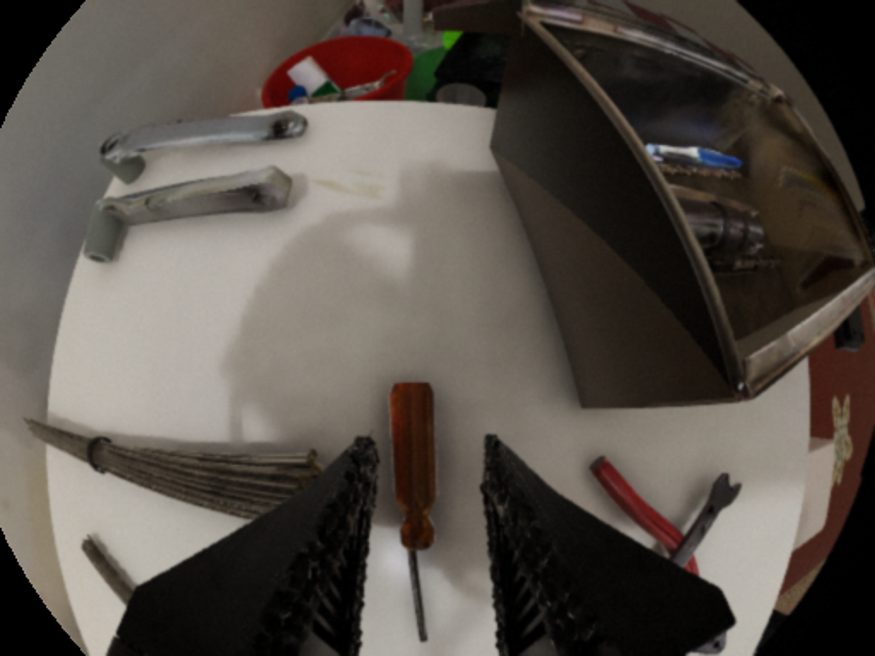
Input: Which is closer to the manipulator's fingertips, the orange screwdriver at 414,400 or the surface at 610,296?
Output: The orange screwdriver.
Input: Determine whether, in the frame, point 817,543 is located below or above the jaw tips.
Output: Below.
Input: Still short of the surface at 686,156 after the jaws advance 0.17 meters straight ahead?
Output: No.
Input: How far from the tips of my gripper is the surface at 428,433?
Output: Around 0.022 meters.
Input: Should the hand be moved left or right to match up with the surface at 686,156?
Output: Right.
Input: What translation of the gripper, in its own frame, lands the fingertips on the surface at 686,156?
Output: 0.178 meters to the right / 0.116 meters up / 0.124 meters forward.
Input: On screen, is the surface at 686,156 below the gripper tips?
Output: No.
